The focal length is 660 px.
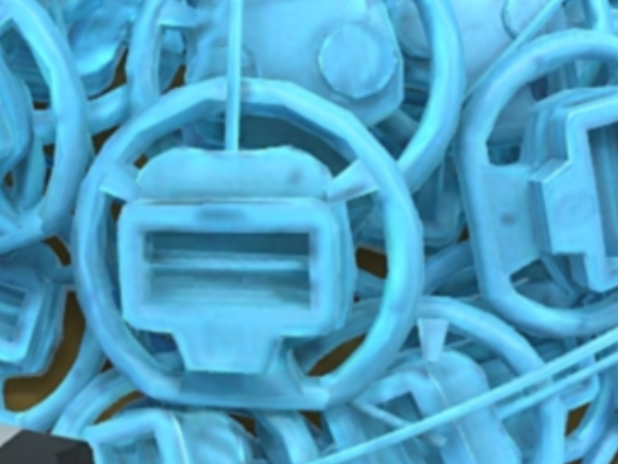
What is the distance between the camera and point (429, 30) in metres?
0.193

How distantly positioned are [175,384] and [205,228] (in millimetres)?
56

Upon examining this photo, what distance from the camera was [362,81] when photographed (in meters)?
0.192

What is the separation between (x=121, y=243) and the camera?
0.583 feet

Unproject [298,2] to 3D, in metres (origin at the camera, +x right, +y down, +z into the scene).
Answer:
(-0.004, -0.071, 0.194)

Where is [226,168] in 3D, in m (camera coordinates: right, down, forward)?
(-0.023, -0.018, 0.183)

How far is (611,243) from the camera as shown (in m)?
0.206

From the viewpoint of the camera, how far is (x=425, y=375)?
19.9 cm

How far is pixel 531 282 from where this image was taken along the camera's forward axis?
0.239 meters

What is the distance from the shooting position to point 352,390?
0.630 feet

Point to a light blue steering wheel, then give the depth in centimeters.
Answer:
(209, 243), 18.6 centimeters

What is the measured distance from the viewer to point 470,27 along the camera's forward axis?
0.723 feet

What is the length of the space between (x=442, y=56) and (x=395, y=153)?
7.5cm
